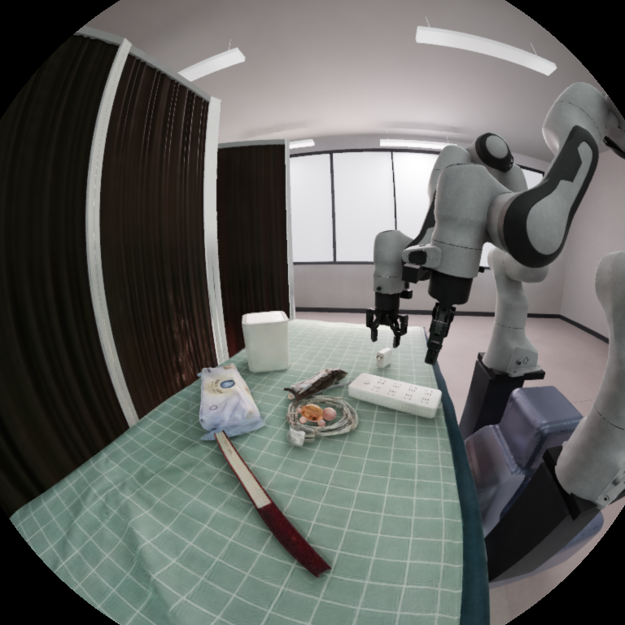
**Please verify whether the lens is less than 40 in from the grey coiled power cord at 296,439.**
yes

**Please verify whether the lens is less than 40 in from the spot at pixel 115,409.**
yes

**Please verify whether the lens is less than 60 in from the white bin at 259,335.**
yes

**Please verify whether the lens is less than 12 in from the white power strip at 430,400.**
no

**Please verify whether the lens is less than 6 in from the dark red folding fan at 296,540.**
no

